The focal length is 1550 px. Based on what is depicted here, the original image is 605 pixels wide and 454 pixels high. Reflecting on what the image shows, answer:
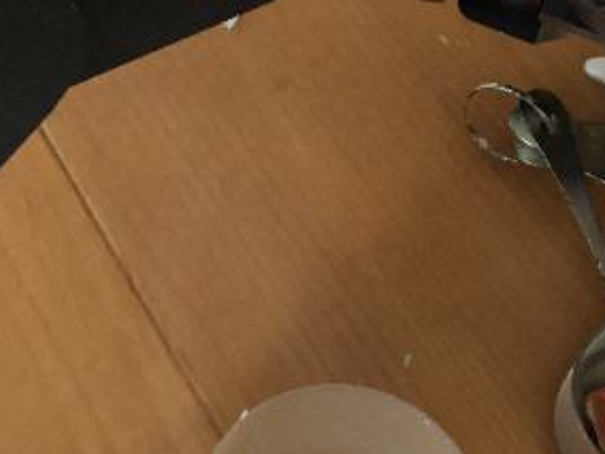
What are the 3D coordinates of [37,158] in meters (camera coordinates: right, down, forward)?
(-0.093, -0.024, 0.546)

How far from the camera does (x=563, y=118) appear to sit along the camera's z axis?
20.64 inches

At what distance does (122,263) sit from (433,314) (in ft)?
0.350

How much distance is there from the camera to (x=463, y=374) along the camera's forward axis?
0.514 metres

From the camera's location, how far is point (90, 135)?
1.812ft

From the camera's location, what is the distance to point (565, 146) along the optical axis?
520 millimetres

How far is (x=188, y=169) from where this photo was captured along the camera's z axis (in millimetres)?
548

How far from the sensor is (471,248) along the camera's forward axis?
54.0cm

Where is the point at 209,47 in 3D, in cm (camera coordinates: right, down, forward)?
(-3.4, -6.6, 57.6)

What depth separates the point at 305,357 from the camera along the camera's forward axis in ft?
1.685

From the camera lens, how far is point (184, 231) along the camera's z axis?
53.5 cm

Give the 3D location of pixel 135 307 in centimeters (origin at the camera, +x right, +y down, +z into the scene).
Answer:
(-5.6, 2.7, 51.8)

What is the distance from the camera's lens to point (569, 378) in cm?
49.2
